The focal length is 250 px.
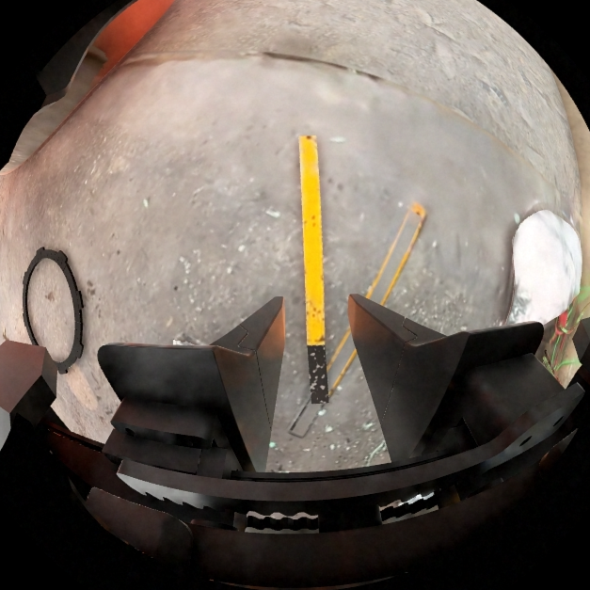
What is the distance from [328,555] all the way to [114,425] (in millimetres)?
50

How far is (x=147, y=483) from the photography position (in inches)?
1.02

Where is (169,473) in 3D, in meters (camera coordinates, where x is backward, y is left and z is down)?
(-0.028, 0.019, 0.027)

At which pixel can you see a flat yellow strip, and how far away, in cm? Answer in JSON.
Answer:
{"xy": [317, 340], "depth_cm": 15.1}

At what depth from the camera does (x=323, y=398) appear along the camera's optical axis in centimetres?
15.5

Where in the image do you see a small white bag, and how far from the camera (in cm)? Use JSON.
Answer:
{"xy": [558, 267], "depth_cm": 12.3}

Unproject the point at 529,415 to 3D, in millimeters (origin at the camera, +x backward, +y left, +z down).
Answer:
(-24, -38, 20)

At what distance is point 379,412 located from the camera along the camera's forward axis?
0.253ft

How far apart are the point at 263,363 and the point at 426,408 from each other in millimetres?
45

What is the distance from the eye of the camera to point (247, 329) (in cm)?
7.4

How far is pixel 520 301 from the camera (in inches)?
5.23

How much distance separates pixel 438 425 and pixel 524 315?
0.523 ft

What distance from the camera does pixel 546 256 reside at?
0.125 metres

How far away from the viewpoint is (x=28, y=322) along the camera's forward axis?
15.3 centimetres

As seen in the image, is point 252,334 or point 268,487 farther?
point 252,334

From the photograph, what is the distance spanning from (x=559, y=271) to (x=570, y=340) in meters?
0.116

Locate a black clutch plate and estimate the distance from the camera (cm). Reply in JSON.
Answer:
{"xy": [77, 295], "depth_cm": 14.8}

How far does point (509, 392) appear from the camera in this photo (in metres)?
0.032

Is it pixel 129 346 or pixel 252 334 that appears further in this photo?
pixel 252 334

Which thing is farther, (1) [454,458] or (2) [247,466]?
(2) [247,466]
